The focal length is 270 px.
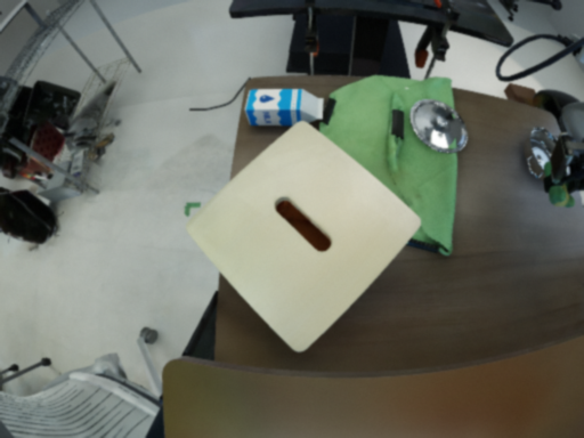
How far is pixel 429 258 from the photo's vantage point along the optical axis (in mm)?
312

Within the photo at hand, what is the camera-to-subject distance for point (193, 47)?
4.857ft

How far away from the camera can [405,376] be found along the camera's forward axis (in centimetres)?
16.7

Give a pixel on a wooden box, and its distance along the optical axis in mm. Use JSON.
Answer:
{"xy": [351, 203], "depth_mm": 225}

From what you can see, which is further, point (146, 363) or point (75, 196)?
point (75, 196)

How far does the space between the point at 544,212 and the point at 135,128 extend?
1709mm

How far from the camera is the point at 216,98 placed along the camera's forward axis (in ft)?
4.292

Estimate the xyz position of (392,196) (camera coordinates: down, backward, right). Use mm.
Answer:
(-19, -224, 86)

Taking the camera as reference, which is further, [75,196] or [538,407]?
[75,196]

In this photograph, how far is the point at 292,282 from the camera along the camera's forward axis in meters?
0.211

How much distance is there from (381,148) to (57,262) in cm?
165.3

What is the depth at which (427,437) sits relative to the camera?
0.491 ft

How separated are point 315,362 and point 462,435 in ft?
0.607

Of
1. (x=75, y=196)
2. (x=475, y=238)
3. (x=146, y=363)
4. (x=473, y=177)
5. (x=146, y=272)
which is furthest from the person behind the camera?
(x=75, y=196)

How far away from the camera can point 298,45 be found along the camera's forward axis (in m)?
0.955

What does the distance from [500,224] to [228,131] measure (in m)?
1.176

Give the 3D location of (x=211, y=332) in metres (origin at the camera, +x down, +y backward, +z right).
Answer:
(0.153, -0.336, -0.108)

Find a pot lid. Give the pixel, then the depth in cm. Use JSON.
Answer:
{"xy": [429, 128], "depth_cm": 35.1}

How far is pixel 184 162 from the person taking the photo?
1206mm
